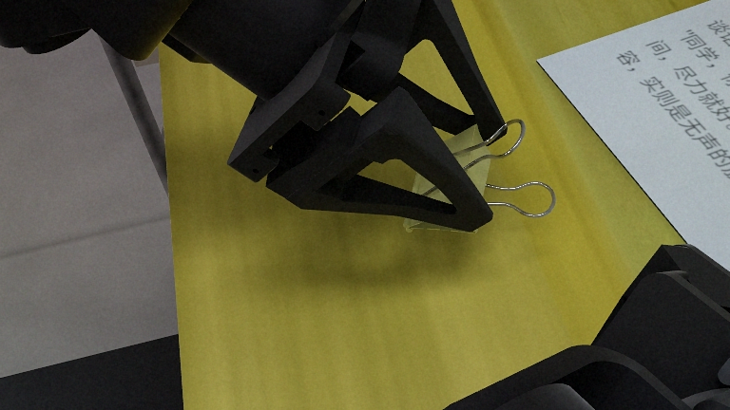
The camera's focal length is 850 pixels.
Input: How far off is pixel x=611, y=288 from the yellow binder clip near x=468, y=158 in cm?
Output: Approximately 8.9 centimetres.
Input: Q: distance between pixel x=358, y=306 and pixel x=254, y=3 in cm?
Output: Approximately 15.2 centimetres.
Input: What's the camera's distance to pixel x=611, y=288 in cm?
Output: Approximately 38.1 centimetres.
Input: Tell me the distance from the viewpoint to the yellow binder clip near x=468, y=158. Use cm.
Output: Approximately 36.8 centimetres.
